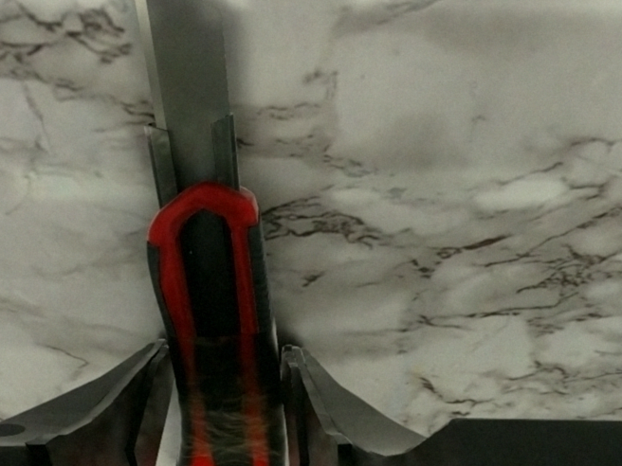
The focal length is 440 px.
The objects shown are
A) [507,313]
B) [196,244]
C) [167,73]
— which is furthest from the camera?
[507,313]

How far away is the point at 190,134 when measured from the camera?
101 millimetres

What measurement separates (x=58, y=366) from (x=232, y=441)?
0.07 meters

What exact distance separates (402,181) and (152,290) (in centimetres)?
8.2

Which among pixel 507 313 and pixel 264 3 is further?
pixel 507 313

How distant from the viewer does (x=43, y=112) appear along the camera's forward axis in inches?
4.14

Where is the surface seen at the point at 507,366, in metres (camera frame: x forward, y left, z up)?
(0.159, -0.069, -0.048)

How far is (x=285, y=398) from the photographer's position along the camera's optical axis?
0.429 feet

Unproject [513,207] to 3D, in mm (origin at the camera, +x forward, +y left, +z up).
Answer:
(130, -57, 7)

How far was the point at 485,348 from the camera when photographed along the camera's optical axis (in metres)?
0.15

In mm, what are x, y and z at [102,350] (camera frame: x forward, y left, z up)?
(141, 71, -40)

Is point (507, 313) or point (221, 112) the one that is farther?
point (507, 313)

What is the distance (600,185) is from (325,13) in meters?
0.09

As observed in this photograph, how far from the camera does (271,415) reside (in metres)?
0.14

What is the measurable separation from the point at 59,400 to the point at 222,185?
0.06m

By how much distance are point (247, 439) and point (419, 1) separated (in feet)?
0.43

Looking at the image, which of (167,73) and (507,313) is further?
(507,313)

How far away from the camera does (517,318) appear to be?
149 millimetres

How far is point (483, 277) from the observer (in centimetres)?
14.0

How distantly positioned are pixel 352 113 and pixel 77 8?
0.225ft

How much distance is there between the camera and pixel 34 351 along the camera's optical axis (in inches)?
5.47

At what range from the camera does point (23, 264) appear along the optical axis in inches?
4.87

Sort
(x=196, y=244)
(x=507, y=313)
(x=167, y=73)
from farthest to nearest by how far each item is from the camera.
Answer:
1. (x=507, y=313)
2. (x=196, y=244)
3. (x=167, y=73)
